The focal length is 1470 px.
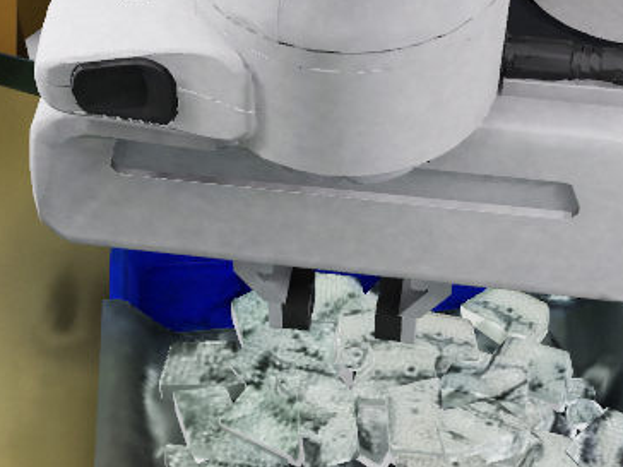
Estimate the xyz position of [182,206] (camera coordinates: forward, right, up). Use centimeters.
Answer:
(46.5, -4.1, 0.9)

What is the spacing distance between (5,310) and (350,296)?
0.17 m

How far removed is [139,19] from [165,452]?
0.29 metres

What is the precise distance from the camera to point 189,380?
25.93 inches

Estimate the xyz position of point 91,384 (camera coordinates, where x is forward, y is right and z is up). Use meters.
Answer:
(0.681, -0.103, -0.070)

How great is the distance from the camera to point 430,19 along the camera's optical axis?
370 millimetres

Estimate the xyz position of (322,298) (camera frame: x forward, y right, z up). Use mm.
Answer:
(678, 5, -30)

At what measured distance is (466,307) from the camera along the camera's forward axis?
69.2 centimetres

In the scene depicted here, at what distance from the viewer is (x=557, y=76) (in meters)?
0.42

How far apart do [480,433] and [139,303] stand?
18.8 cm

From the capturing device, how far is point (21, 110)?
2.616ft

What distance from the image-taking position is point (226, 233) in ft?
1.55

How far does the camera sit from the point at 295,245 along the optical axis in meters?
0.47

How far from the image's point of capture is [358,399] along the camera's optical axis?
0.64 meters

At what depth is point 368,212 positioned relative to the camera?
455 millimetres
